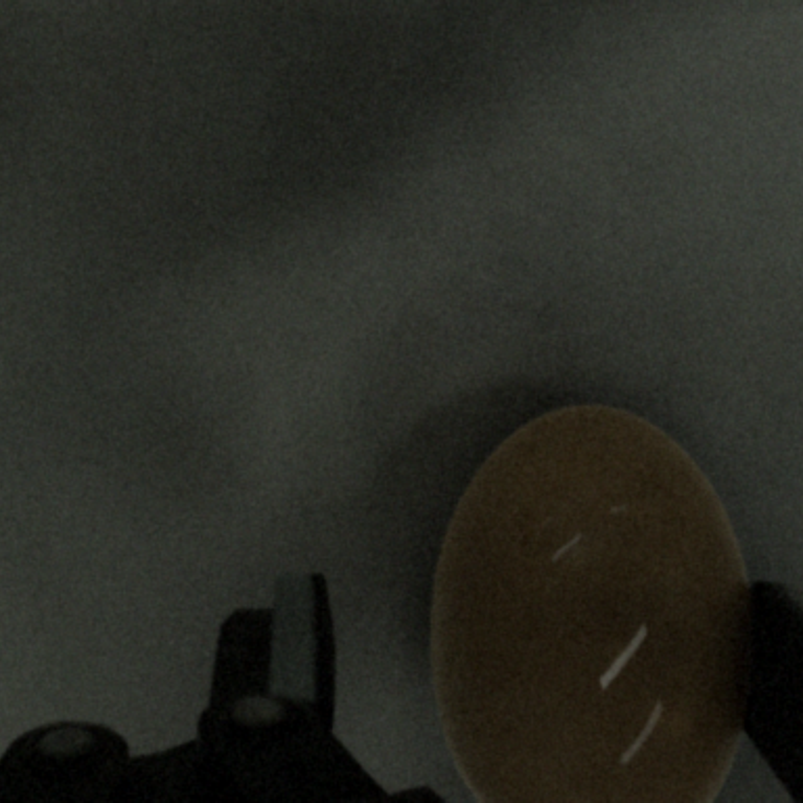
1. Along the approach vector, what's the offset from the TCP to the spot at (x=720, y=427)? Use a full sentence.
The axial distance from the jaws to the spot at (x=720, y=427) is 2.2 centimetres.
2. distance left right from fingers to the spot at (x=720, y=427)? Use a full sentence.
The TCP must translate sideways to align with the spot at (x=720, y=427), by 3.4 centimetres to the right.
